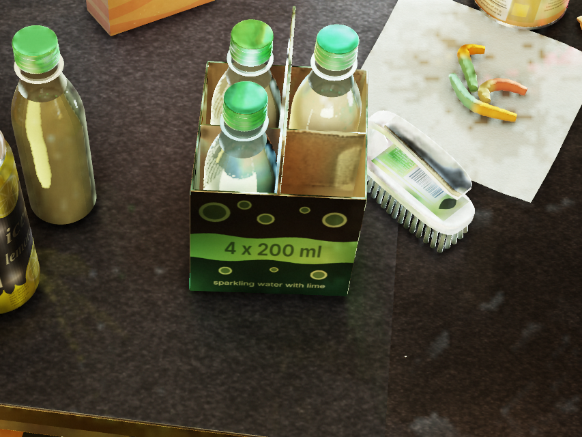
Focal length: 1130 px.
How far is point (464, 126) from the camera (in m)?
0.881
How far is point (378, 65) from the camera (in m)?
0.913
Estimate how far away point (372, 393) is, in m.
0.749
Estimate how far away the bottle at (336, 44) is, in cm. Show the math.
True size ≈ 3.0 cm
Opposite edges: (332, 71), (340, 24)
Apparent size = √((340 - 332)² + (71 - 24)²) = 48 px
Depth = focal length · true size / apparent size = 1130 · 3.0 / 48 = 70.6 cm
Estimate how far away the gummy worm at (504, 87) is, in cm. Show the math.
True size ≈ 3.6 cm
Opposite edges: (477, 94), (520, 84)
Apparent size = √((520 - 477)² + (94 - 84)²) = 44 px
Depth = focal length · true size / apparent size = 1130 · 3.6 / 44 = 92.5 cm
